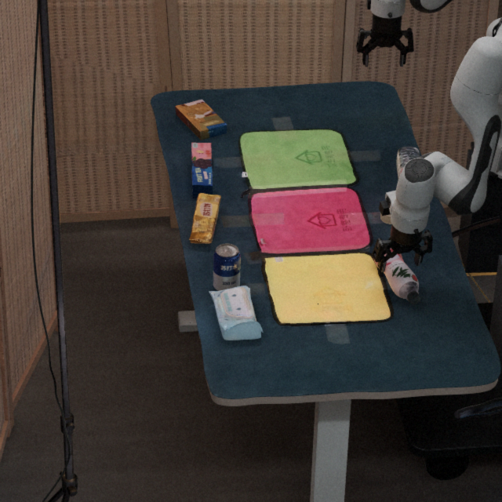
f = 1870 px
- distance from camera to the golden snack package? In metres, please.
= 4.79
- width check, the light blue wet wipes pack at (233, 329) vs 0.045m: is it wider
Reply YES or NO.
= YES
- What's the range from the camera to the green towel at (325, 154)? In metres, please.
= 5.10
